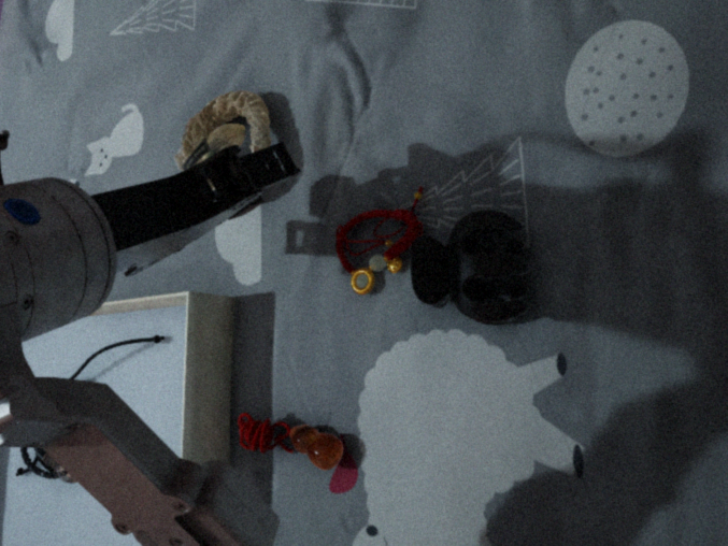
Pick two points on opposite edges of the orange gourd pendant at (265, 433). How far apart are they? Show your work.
Physical size ≈ 1.8 cm
Endpoints: (261, 452), (269, 418)
Apparent size = √((269 − 261)² + (452 − 418)²) = 35 px
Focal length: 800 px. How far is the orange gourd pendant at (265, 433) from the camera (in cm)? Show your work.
Distance from the camera = focal length × physical size ÷ apparent size = 800 × 1.8 ÷ 35 = 41.1 cm
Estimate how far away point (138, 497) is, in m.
0.289
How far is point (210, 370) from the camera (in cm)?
45.3
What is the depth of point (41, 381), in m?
0.263
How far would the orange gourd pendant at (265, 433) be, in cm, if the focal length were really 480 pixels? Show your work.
Distance from the camera = focal length × physical size ÷ apparent size = 480 × 1.8 ÷ 35 = 24.7 cm
